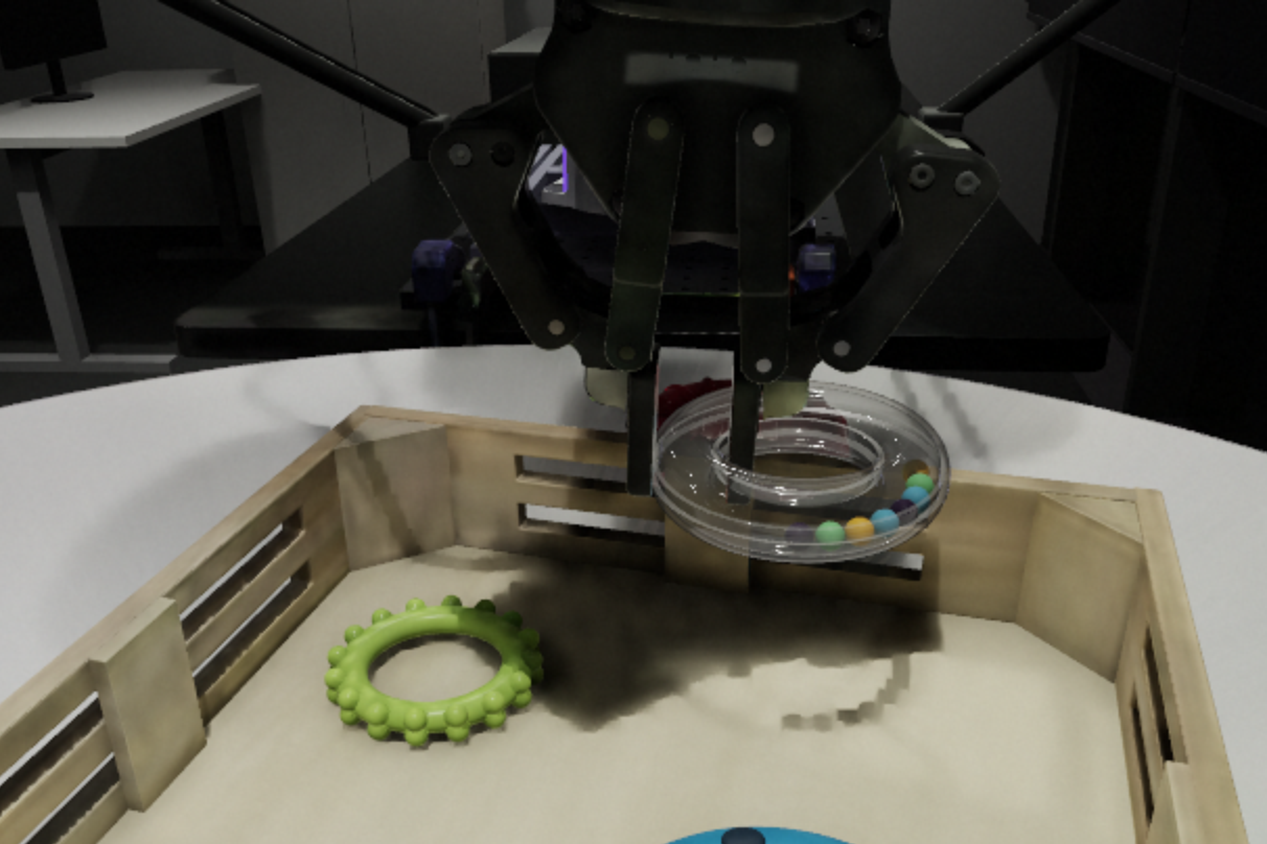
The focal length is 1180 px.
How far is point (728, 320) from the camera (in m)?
0.757
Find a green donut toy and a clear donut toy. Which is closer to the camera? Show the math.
Green donut toy: at (371, 707), depth: about 34.5 cm
Clear donut toy: at (770, 519), depth: about 29.5 cm
Depths: 29.5 < 34.5
Answer: clear donut toy
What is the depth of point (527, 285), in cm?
29.5
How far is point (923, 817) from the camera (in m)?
0.319
